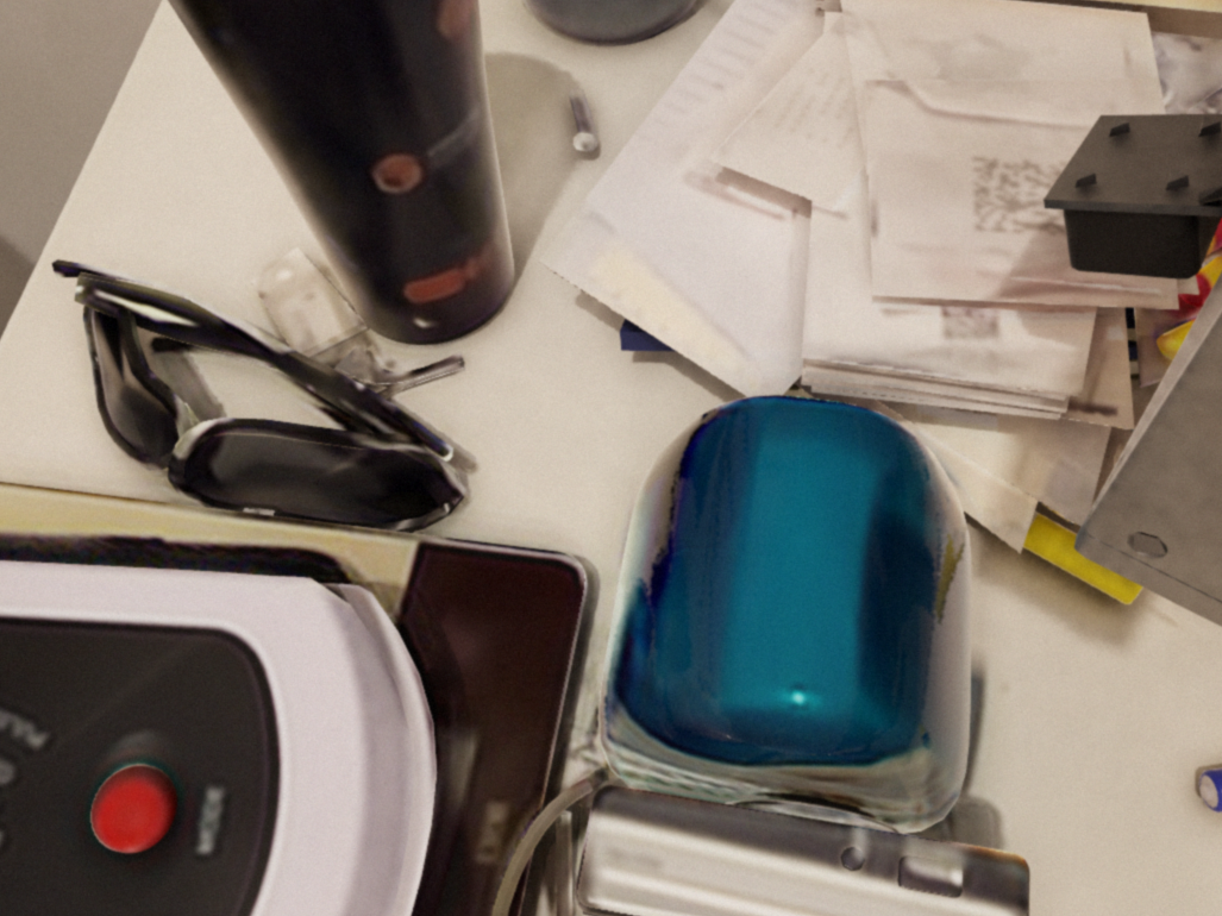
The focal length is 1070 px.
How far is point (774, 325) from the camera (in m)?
0.292
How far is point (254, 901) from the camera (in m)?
0.218
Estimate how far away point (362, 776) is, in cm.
22.7
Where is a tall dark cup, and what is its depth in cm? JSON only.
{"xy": [333, 60], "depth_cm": 24.1}
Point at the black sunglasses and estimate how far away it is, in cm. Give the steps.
Position in the image: (359, 483)
Edge pixels: (192, 500), (278, 341)
Apparent span = sqrt((278 - 192)**2 + (500 - 341)**2) = 181 px
True span ~ 5.4 cm
Depth = focal length * true span / apparent span = 1070 * 5.4 / 181 = 31.9 cm
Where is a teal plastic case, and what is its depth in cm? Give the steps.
Position in the image: (810, 535)
Edge pixels: (619, 575), (970, 634)
Apparent span = sqrt((970 - 619)**2 + (634 - 575)**2) = 356 px
True span ~ 8.7 cm
Depth = focal length * true span / apparent span = 1070 * 8.7 / 356 = 26.1 cm
